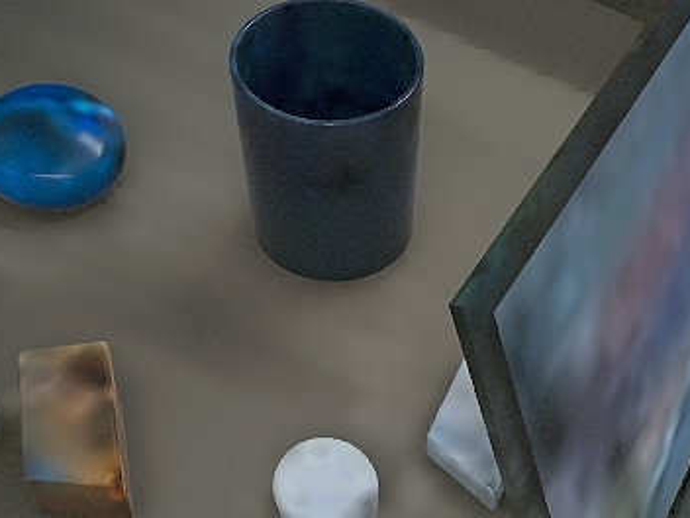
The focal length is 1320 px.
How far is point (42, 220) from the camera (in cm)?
63.5
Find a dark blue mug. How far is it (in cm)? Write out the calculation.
Position in the image: (363, 148)
Opposite edges: (241, 141), (418, 141)
Apparent size = 418 - 241 = 177 px
True size ≈ 7.7 cm
Depth = focal length × true size / apparent size = 1320 × 7.7 / 177 = 57.4 cm
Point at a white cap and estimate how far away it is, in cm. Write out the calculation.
Position in the image: (324, 491)
Opposite edges: (272, 492), (378, 492)
Apparent size = 378 - 272 = 106 px
True size ≈ 4.3 cm
Depth = focal length × true size / apparent size = 1320 × 4.3 / 106 = 53.5 cm
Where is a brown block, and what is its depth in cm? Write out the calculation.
Position in the image: (59, 413)
Opposite edges: (62, 347), (80, 517)
Apparent size = √((80 - 62)² + (517 - 347)²) = 171 px
True size ≈ 7.2 cm
Depth = focal length × true size / apparent size = 1320 × 7.2 / 171 = 55.6 cm
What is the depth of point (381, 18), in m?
0.582
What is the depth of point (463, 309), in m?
0.382
